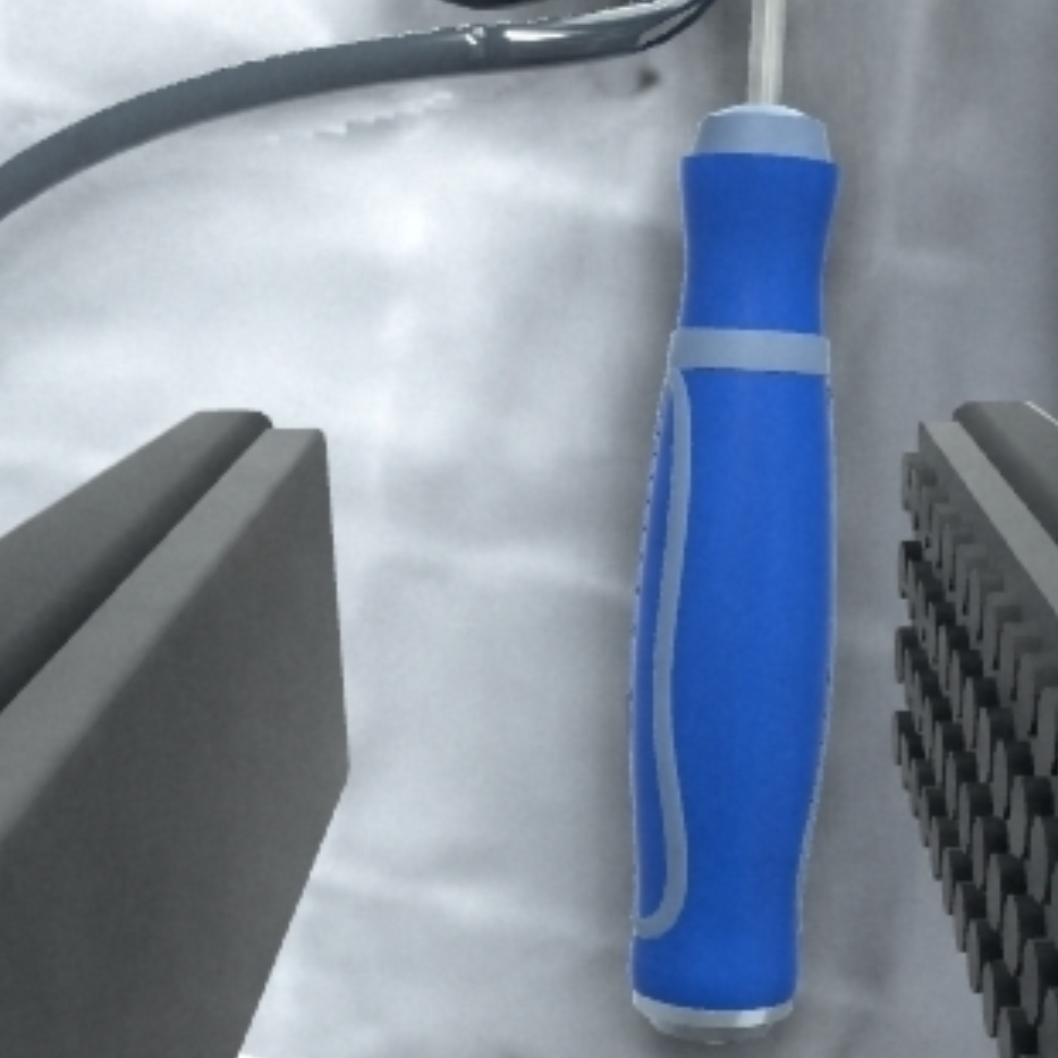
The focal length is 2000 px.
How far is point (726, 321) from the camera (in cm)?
20.2
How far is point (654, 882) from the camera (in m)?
0.214
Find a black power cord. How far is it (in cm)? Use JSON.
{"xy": [25, 168], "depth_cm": 20.2}
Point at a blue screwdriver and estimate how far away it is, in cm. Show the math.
Pixel: (722, 964)
Opposite edges: (643, 514), (836, 525)
Size in the image = sqrt((836 - 643)**2 + (525 - 514)**2) = 193 px
Physical size ~ 2.0 cm
Depth = focal length * physical size / size in the image = 2000 * 2.0 / 193 = 20.7 cm
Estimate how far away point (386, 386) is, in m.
0.225
